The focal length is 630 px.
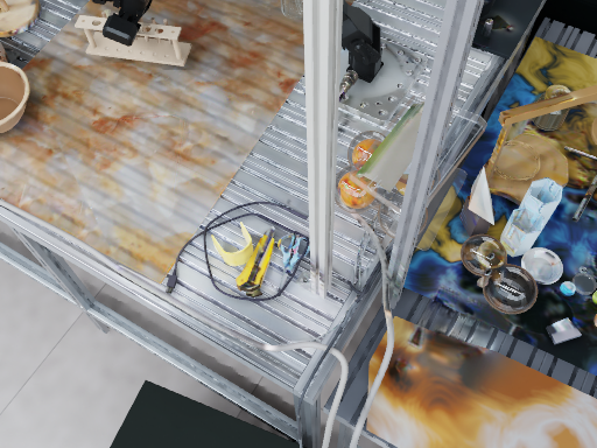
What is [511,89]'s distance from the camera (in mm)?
1547

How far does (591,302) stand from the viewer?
49.89 inches

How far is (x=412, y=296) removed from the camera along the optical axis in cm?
128.5

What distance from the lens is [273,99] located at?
4.666 feet

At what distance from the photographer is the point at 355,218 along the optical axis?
1264mm

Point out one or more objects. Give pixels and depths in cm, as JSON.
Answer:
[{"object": "yellow utility knife", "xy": [254, 280], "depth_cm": 118.1}, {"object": "dark round container", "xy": [515, 294], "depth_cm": 118.7}, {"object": "wooden test tube rack", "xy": [146, 47], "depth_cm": 145.0}, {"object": "pyramid", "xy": [480, 200], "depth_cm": 126.7}, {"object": "black cable", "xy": [170, 281], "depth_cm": 119.7}, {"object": "light blue pen holder", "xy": [524, 235], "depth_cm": 124.1}]

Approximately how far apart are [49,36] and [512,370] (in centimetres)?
130.0

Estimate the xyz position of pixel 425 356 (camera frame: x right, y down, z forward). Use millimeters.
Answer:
(245, 256, 1223)

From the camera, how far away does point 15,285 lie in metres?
2.04

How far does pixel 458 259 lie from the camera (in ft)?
4.34

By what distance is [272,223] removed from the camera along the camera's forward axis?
127.8cm

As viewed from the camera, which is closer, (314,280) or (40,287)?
(314,280)

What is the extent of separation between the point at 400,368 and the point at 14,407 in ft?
4.05

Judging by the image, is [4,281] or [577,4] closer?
[577,4]

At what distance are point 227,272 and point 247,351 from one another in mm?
164

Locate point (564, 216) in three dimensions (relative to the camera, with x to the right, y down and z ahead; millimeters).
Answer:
(577, -16, 1367)

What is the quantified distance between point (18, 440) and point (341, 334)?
1170 millimetres

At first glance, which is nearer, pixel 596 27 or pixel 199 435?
pixel 199 435
